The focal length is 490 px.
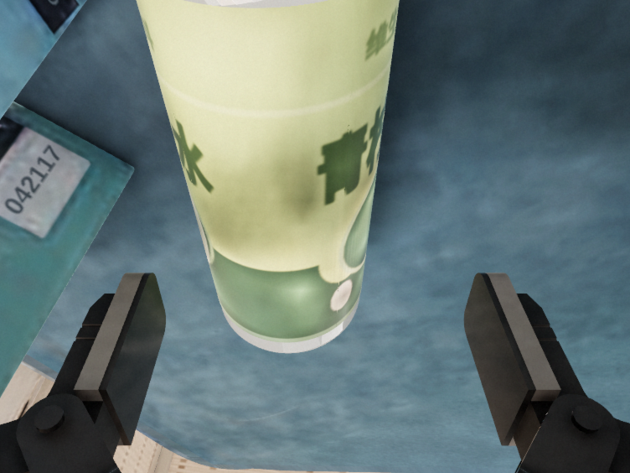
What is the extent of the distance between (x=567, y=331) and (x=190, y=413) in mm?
329

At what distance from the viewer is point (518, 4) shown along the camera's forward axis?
5.51 inches

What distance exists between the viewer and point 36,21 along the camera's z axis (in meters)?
0.129

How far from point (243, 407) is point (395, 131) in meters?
0.314

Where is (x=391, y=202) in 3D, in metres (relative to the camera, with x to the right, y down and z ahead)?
(0.033, -0.014, 0.207)

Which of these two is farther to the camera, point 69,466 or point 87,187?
point 87,187

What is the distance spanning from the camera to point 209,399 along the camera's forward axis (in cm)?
41.3

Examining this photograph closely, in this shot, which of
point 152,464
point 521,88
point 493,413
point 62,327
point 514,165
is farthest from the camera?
point 152,464

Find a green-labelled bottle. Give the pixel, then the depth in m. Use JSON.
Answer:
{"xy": [276, 71], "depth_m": 0.098}

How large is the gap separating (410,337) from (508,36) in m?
0.188

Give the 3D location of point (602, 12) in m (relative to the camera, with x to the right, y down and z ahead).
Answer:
(0.082, -0.064, 0.139)

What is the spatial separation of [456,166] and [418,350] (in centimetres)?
15.1

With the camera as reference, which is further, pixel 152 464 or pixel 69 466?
pixel 152 464

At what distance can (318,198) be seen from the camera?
128 millimetres

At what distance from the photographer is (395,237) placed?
224 millimetres

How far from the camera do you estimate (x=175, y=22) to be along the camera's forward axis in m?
0.095

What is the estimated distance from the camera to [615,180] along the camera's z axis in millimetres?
184

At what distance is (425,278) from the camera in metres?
0.245
